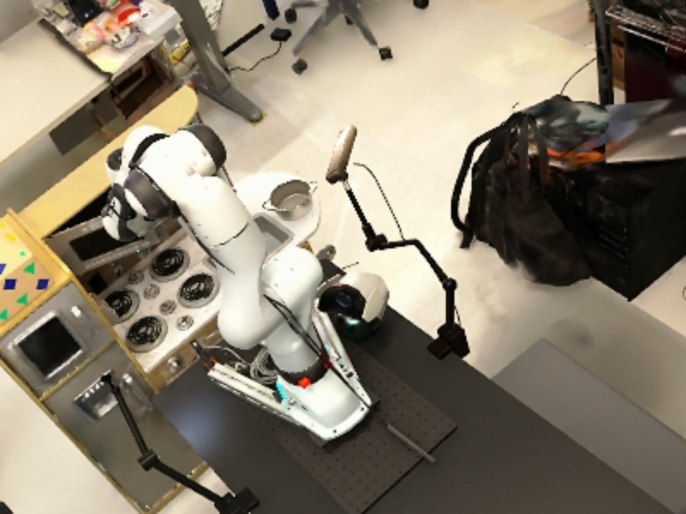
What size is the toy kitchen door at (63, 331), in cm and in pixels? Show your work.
Physical span ≈ 24.8 cm
Endpoints: (15, 370), (92, 309)
Span in the image = √((92 − 15)² + (370 − 309)²) = 98 px
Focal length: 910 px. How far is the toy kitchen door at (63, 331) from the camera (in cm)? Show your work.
Distance from the camera = focal length × physical span ÷ span in the image = 910 × 24.8 ÷ 98 = 230.3 cm
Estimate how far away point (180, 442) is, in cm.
285.2
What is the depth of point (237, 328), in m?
1.814
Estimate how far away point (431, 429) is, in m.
2.000
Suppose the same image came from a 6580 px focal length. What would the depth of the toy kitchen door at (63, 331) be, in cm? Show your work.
Distance from the camera = focal length × physical span ÷ span in the image = 6580 × 24.8 ÷ 98 = 1665.1 cm
